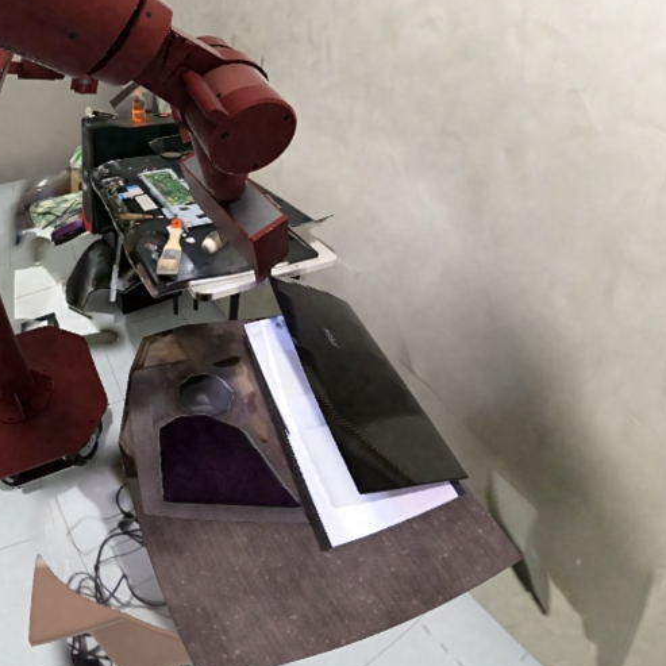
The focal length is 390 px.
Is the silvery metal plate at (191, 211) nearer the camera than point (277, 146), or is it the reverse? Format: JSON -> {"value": "point (277, 146)"}
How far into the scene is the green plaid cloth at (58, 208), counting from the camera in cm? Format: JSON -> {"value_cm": 120.8}
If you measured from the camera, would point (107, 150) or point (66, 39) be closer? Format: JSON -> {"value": "point (66, 39)"}
